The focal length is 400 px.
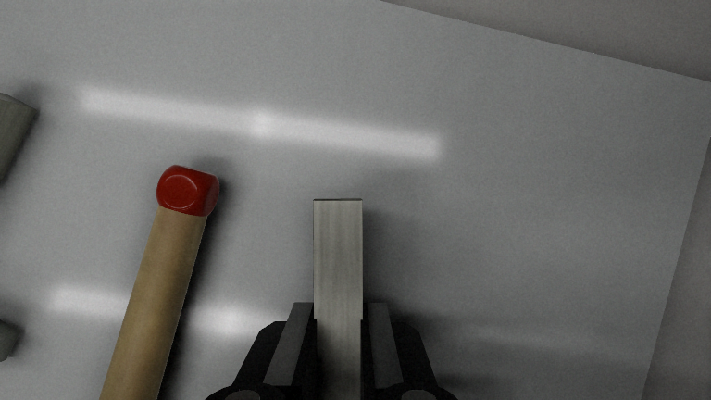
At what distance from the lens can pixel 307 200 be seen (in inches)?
4.65

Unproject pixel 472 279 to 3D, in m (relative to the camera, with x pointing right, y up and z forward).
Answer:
(0.034, -0.023, 0.118)

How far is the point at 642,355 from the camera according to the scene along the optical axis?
0.117m

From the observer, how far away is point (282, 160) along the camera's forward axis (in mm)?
118

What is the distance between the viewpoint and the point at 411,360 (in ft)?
0.255

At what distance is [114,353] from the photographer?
10.6 cm

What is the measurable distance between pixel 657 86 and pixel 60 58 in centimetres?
17.4

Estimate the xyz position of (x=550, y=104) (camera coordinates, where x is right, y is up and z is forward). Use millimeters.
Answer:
(57, 28, 117)

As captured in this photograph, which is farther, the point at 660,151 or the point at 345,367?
the point at 660,151

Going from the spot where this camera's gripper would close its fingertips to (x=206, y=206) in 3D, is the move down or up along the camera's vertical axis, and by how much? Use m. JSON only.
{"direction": "up", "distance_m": 0.034}

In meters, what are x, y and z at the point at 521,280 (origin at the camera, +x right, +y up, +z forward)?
(0.048, -0.023, 0.117)

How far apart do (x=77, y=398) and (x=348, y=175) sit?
104 mm

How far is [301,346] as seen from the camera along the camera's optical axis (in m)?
0.076

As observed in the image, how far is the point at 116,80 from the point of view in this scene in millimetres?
118

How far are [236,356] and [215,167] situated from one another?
0.184ft

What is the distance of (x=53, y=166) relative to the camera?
11.9 centimetres

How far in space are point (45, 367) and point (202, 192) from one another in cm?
7.5

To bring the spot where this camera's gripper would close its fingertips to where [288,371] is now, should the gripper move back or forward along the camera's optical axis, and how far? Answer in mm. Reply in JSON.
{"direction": "back", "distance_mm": 32}

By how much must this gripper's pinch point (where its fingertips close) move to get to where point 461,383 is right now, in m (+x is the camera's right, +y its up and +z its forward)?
(0.035, -0.018, 0.019)

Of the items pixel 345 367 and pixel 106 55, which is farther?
pixel 106 55

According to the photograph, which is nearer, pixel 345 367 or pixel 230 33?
pixel 345 367

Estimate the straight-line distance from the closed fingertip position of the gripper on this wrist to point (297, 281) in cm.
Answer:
2.6

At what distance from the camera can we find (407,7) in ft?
0.384

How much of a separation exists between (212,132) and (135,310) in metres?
0.052

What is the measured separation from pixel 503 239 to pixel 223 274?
0.083 metres
